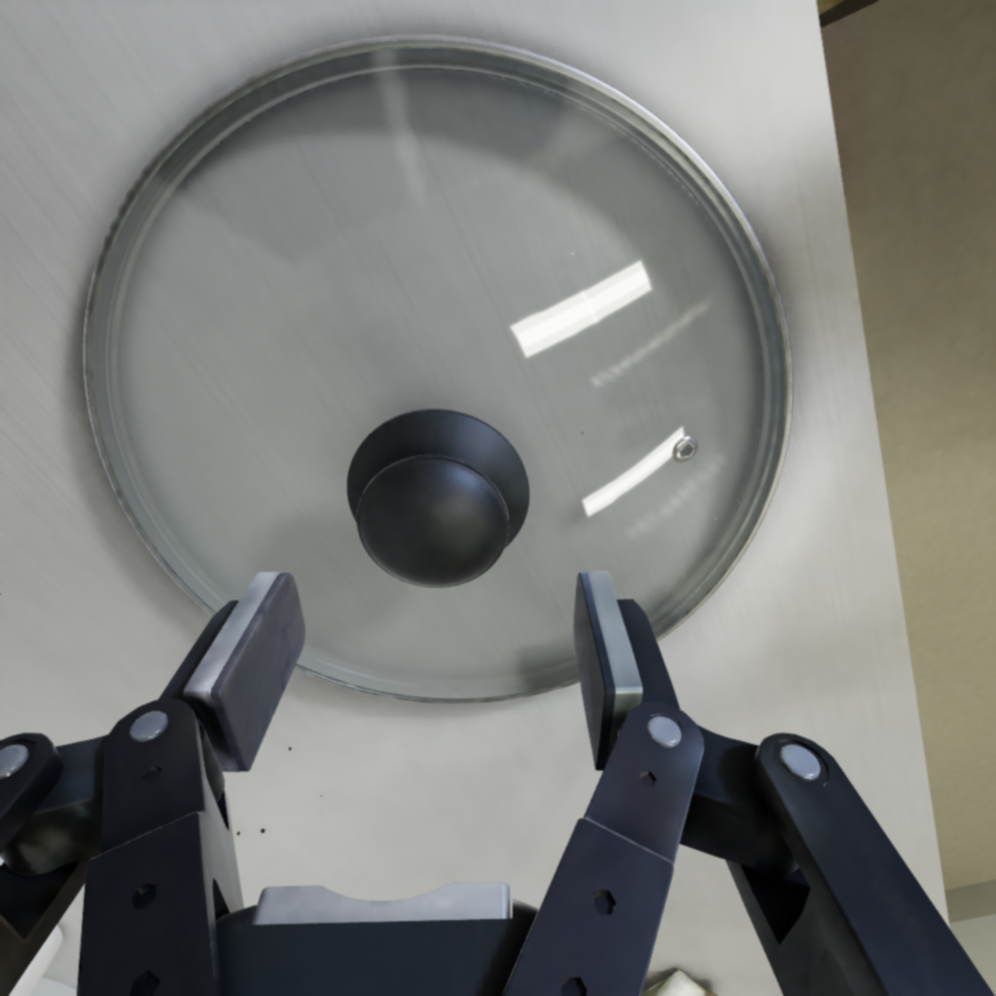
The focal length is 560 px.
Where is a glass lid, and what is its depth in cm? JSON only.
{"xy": [491, 243], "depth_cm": 15.6}
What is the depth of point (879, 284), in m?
1.058
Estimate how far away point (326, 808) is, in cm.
32.6
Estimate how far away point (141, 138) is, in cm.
16.5
